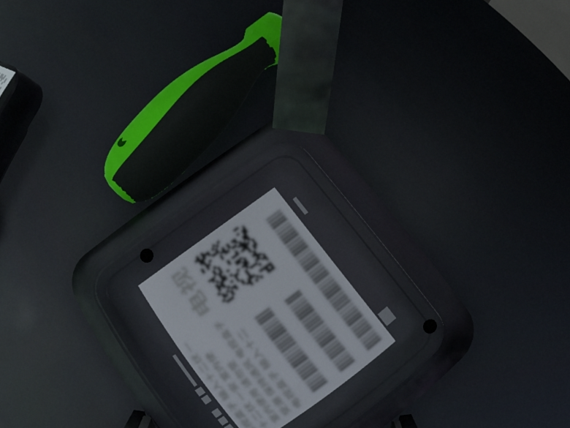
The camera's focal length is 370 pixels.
- Looking at this photo, what's the depth of the black box @ (282, 229)? Use a full sentence.
- The distance between the camera and the black box @ (282, 229) comes out to 108 millimetres.
- Give me the range from the camera to the screwdriver @ (165, 121). Use a full sentence.
- From the lens, the screwdriver @ (165, 121) is about 122 millimetres away.
- Depth reading at the spot at (257, 421)? Use a full sentence.
- The camera depth at the spot at (257, 421) is 94 millimetres.
- If I'm looking through this camera, how far away is the spot at (200, 293)? Use a full sentence.
- In camera coordinates, the spot at (200, 293) has a depth of 103 millimetres.
- Which has more distance from the camera: the spot at (435, 307) or the spot at (221, 94)? Use a full sentence.
- Measured from the camera, the farther of the spot at (221, 94) and the spot at (435, 307) is the spot at (221, 94).
- i need the depth for the spot at (248, 394)
Use a full sentence.
- The spot at (248, 394) sits 96 millimetres from the camera.
- The spot at (158, 220) — depth? Use a full sentence.
- The picture puts the spot at (158, 220) at a depth of 114 millimetres.
- Tell me how far into the scene the spot at (231, 264) sits, measured from the camera. Use a full sentence.
- Measured from the camera, the spot at (231, 264) is 106 millimetres away.
